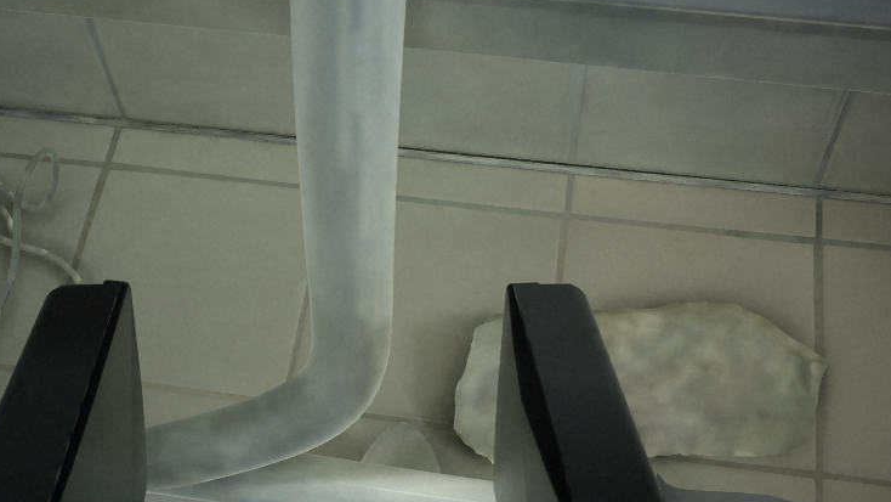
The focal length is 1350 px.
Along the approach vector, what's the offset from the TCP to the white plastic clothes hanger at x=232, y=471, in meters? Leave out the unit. 0.010
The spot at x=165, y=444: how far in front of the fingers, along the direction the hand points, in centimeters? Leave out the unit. 1.2
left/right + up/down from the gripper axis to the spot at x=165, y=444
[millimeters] left by 16; down by 15
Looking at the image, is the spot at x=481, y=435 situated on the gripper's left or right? right
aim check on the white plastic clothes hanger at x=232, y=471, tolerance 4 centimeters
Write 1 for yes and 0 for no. 1
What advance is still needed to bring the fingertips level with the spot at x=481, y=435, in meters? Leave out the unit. 0.366
